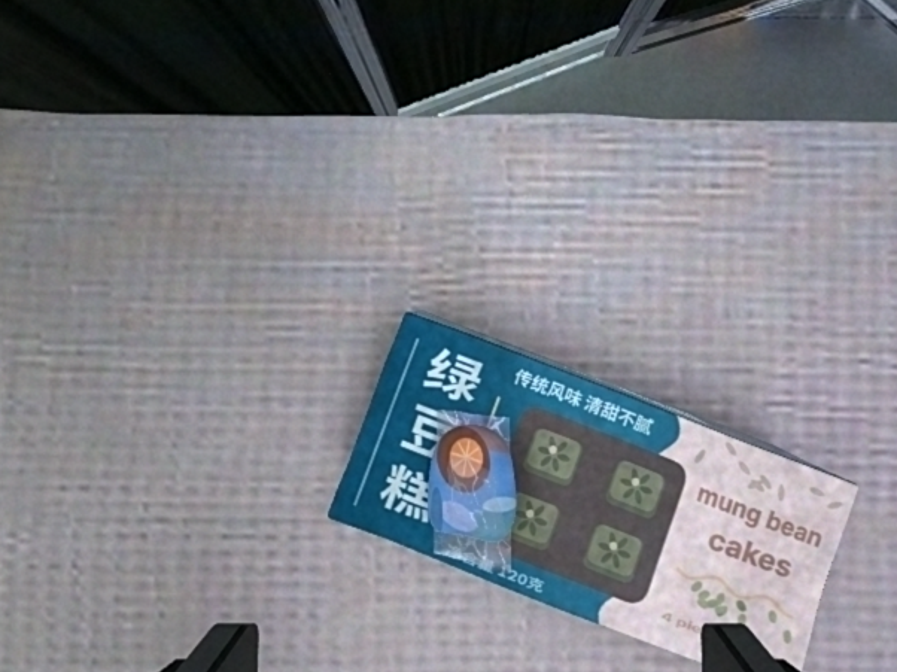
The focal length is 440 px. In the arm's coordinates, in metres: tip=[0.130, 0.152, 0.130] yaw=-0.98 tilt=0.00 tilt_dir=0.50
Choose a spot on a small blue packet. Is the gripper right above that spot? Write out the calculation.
Small blue packet: pixel (470, 507)
Going straight down, the gripper lands at: (478, 479)
Error right in the picture ~ -0.004 m
Error up in the picture ~ -0.011 m
Picture right, in the arm's axes = (cos(yaw), sin(yaw)) = (cos(-0.98), sin(-0.98)) = (0.557, -0.830)
Picture up, in the arm's axes = (-sin(yaw), cos(yaw)) = (0.830, 0.557)
Move = error right * picture right + error up * picture up = -0.004 * (0.557, -0.830) + (-0.011) * (0.830, 0.557) = (-0.011, -0.003) m
Target = tip + move = (0.130, 0.152) + (-0.011, -0.003) = (0.119, 0.149) m
Distance to move = sqrt((-0.011)**2 + (-0.003)**2) = 0.011 m
Lined up (within 0.02 m)? 0.011 < 0.02, so yes
